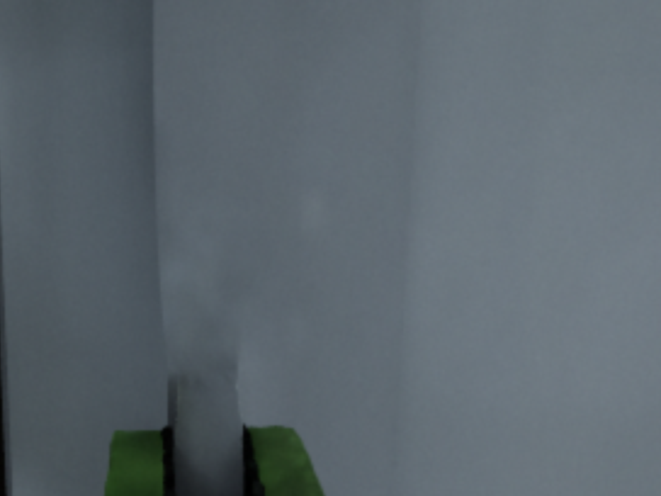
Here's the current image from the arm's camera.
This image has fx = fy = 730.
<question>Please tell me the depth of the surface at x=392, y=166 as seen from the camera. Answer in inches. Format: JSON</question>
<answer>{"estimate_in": 6.6}</answer>
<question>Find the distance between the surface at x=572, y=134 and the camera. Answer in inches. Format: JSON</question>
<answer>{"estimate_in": 8.2}</answer>
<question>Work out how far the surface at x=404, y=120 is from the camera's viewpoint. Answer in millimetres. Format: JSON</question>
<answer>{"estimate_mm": 168}</answer>
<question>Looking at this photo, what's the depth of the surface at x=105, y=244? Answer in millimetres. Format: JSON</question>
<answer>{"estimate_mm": 140}</answer>
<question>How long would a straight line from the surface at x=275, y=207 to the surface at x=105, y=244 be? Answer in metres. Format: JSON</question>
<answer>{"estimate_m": 0.037}</answer>
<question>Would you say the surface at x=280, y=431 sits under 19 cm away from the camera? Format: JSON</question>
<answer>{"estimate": true}</answer>
